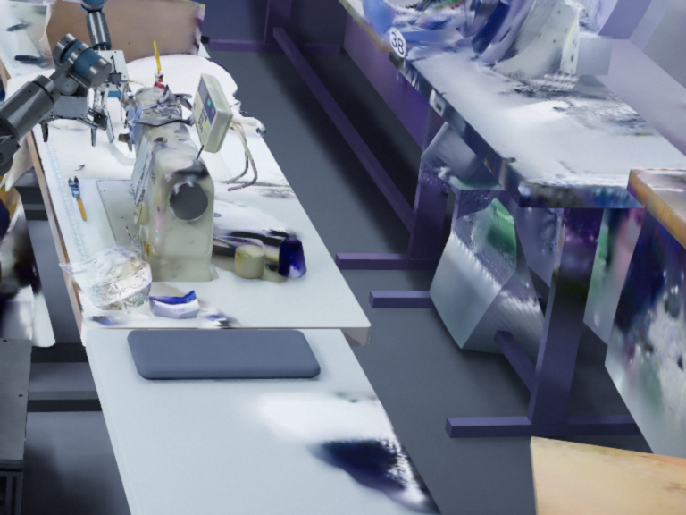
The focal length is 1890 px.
For this image, determine the depth of the beige cylinder near column 244, row 261.
From the viewpoint of this photo, the beige cylinder near column 244, row 261 is 12.2ft away.

What's the range from the camera to the plastic bag near column 110, row 275?
Along the camera's viewing axis, the plastic bag near column 110, row 275 is 11.9ft out.

is the dark grey knob near column 184, row 203 more distant from the lens than the spot at column 420, row 408
no

Who's closer to the camera, the spot at column 340, row 248 or the blue-white pack near column 173, row 305?
Comparing how far the spot at column 340, row 248 and the blue-white pack near column 173, row 305 are from the camera, the nearer is the blue-white pack near column 173, row 305.

Give me the depth of the dark purple tapered cylinder near column 290, row 250.
The dark purple tapered cylinder near column 290, row 250 is at a depth of 12.3ft.

whether the dark blue-grey slab near column 176, row 359 is farther from the viewer than the spot at column 122, row 226
no

